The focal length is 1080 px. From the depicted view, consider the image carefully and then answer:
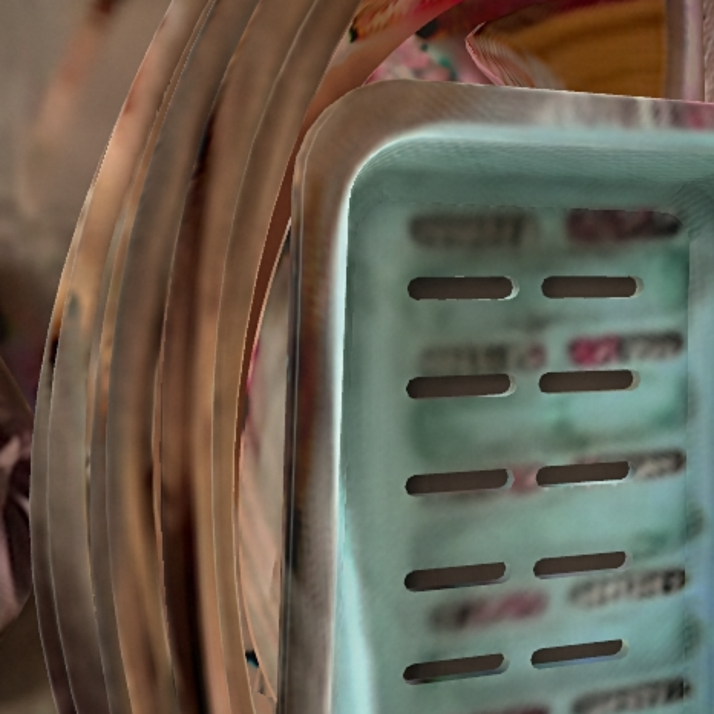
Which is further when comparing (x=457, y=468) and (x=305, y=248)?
(x=457, y=468)

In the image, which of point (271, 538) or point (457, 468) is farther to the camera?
point (271, 538)

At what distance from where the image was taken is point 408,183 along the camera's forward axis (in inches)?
6.84

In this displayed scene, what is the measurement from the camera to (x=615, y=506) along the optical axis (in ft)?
0.63

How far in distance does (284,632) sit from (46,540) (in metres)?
0.11

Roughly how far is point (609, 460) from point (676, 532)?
0.02 meters

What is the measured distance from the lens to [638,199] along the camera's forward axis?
0.19m

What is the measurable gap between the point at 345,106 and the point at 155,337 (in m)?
0.07

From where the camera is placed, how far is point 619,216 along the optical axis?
18.7 cm

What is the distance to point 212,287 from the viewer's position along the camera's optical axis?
20.1 cm

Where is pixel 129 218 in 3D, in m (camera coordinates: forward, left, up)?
(0.214, 0.044, 0.027)

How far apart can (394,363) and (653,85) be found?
15.7 cm

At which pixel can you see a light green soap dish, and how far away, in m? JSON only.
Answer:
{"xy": [509, 186], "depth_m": 0.178}

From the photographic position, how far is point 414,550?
182 mm

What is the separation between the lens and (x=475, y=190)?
0.18 metres

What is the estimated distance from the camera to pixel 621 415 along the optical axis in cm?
19.0

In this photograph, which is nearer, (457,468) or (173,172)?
(457,468)

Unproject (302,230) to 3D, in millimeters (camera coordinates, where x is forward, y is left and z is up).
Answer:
(149, 7, 17)
